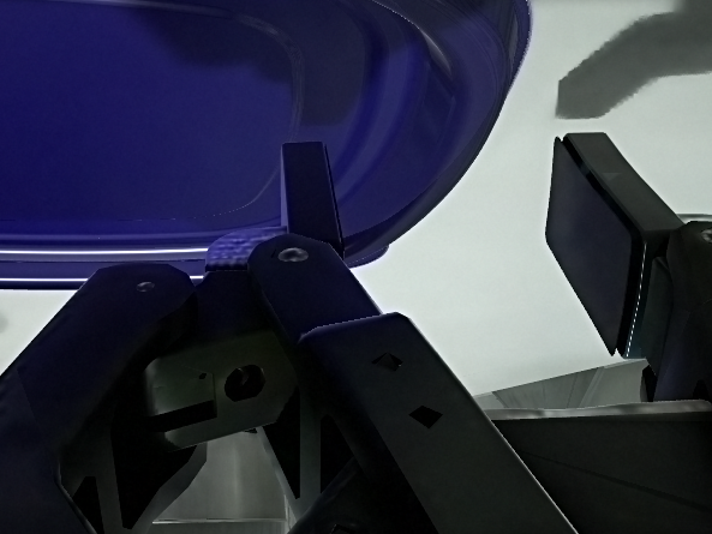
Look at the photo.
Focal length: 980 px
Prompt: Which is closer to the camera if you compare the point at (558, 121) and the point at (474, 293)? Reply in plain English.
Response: The point at (558, 121) is nearer.

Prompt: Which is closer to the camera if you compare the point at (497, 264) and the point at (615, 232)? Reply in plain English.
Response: The point at (615, 232) is nearer.

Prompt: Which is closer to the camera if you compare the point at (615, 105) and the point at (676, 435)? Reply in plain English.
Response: The point at (676, 435) is nearer.

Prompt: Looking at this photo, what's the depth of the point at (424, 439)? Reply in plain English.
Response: It's about 87 mm away.

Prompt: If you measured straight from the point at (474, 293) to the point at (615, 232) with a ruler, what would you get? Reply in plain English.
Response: About 181 mm apart.

